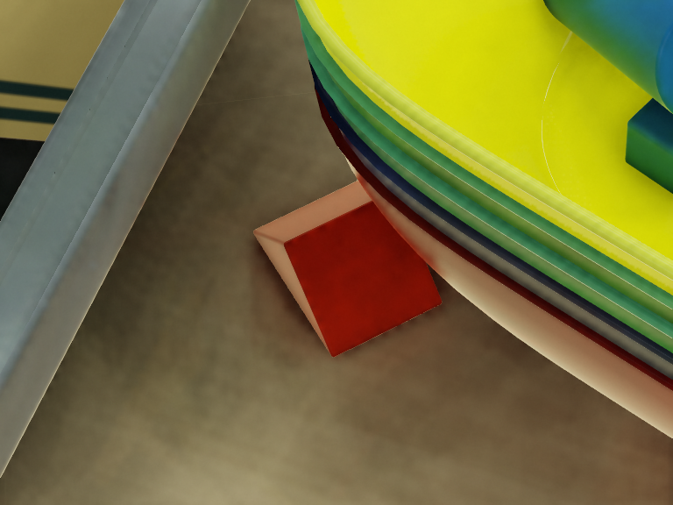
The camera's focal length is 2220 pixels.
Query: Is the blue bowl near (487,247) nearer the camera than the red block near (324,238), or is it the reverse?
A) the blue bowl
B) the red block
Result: A
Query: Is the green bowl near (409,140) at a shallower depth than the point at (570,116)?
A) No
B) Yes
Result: B
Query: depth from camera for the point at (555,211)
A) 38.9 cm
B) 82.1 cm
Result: A
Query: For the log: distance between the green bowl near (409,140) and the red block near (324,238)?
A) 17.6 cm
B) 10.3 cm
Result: B
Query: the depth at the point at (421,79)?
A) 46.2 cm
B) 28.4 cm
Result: A
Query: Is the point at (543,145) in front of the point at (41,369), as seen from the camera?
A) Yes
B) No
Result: B
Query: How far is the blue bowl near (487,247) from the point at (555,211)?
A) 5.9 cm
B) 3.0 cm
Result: B
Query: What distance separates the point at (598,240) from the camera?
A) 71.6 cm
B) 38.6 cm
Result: B
